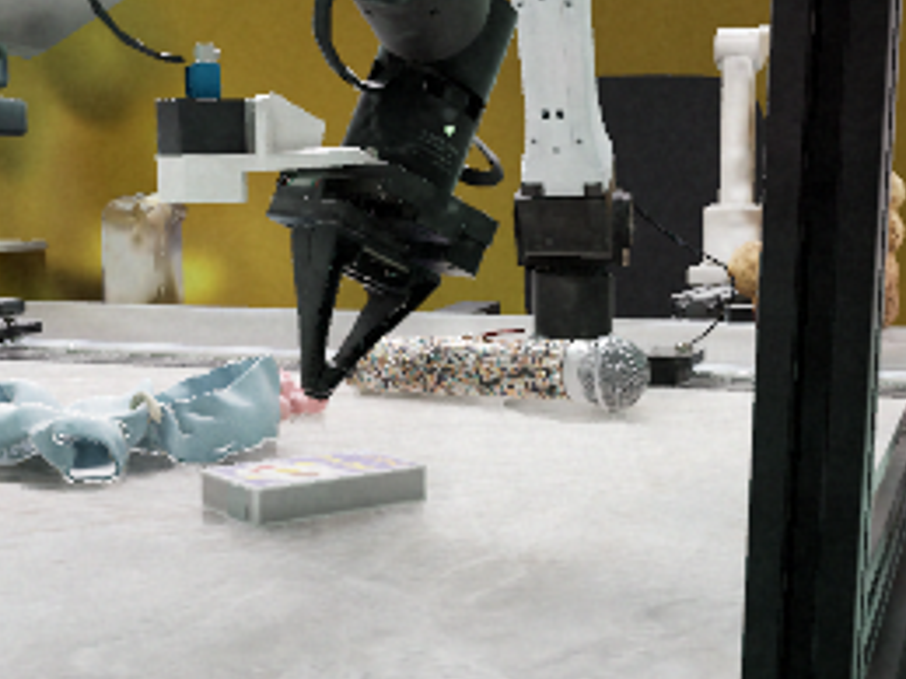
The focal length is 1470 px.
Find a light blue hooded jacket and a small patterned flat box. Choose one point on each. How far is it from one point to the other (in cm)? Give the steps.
Light blue hooded jacket: pixel (183, 414), depth ≈ 78.9 cm
Small patterned flat box: pixel (320, 477), depth ≈ 65.8 cm
Offset across the image ≈ 10.0 cm
Depth offset = 78.9 − 65.8 = 13.1 cm
Distance = √(offset across the image² + depth offset²) = √(10.0² + 13.1²) = 16.5 cm
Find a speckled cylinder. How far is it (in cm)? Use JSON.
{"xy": [620, 379], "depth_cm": 94.6}
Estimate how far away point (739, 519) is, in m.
0.661
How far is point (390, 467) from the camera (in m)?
0.683
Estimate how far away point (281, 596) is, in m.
0.534
